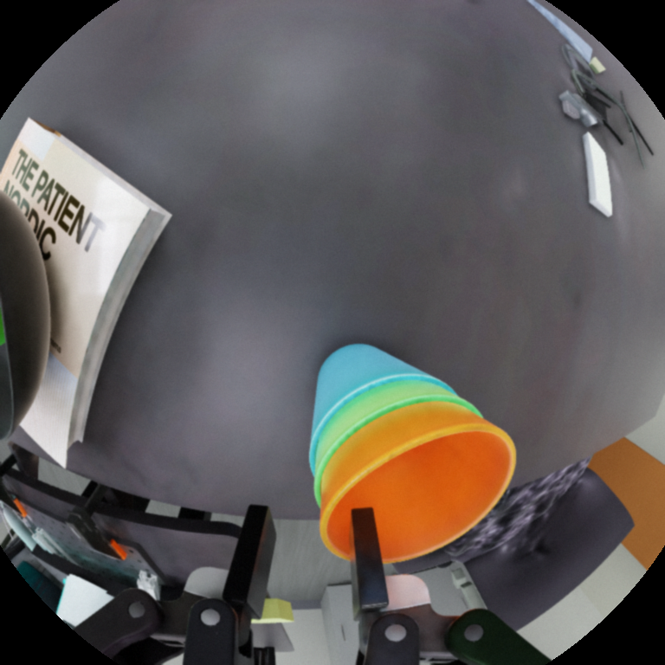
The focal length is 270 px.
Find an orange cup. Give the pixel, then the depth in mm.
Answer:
(429, 462), 130 mm

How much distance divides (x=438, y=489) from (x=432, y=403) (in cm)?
6.5

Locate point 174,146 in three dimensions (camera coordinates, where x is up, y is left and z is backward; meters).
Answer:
(0.129, 0.110, -0.136)

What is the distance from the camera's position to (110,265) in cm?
11.5

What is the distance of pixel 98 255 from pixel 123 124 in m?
0.12

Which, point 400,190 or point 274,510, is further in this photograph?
point 274,510

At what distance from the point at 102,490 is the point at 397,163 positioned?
0.45m

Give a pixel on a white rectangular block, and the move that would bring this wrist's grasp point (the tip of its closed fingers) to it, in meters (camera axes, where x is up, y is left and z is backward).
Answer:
[604, 199], offset (0.230, -0.340, -0.102)

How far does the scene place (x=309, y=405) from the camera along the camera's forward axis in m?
0.20

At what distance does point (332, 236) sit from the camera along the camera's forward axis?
17.0cm

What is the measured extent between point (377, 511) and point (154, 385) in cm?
17.9

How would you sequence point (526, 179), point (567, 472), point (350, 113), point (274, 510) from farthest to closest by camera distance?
point (567, 472) → point (274, 510) → point (526, 179) → point (350, 113)

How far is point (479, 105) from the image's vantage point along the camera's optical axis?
15.3 cm

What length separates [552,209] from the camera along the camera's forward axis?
7.39 inches

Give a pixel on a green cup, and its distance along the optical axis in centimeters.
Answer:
[371, 398], 9.9 centimeters

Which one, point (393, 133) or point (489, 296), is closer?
point (393, 133)

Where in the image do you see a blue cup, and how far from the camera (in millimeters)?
(334, 390), 122 millimeters

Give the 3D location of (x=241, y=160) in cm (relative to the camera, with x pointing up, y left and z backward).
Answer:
(11.3, 6.0, -14.8)

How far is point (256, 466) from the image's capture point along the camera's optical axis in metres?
0.21

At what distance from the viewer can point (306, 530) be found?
1224 mm

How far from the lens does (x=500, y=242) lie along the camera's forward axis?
0.19 metres
